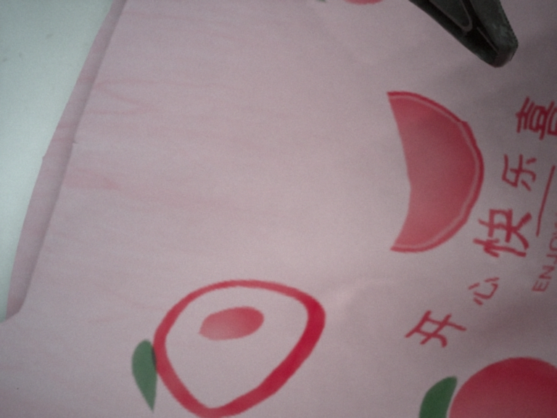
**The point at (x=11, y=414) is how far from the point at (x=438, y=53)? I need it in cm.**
20.1

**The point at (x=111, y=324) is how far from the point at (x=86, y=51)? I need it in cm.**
13.2

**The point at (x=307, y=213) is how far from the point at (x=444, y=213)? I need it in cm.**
4.6

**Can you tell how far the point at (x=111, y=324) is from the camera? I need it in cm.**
69.2

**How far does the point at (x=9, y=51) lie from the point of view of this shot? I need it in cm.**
77.8

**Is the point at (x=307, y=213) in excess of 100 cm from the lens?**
No

